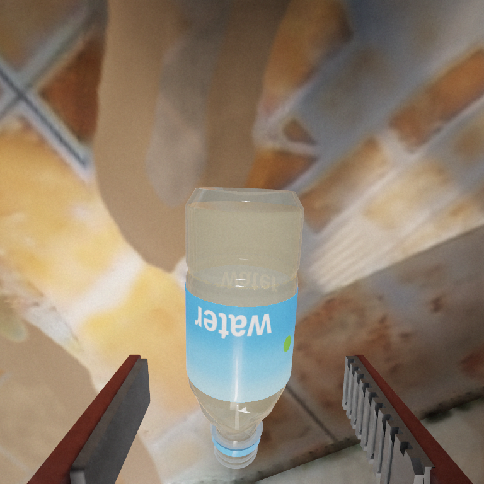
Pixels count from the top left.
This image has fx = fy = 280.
Q1. I'm trying to aim at the clear plastic bottle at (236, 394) — tell me the sideways and up/down shift. Use inches. Answer in JSON. Use signs: + is right and down.
A1. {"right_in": -0.2, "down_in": 1.0}

Q2. For alignment with pixel (478, 465), would you move the gripper left or right? Answer in JSON.
A2. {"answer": "right"}

Q3. How would you describe where pixel (297, 468) is, relative to the fingers, on all three gripper axes, in inches? Answer in JSON. Count right and down and forward as positive.
A3. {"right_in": 1.6, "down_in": 5.4, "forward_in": 3.3}

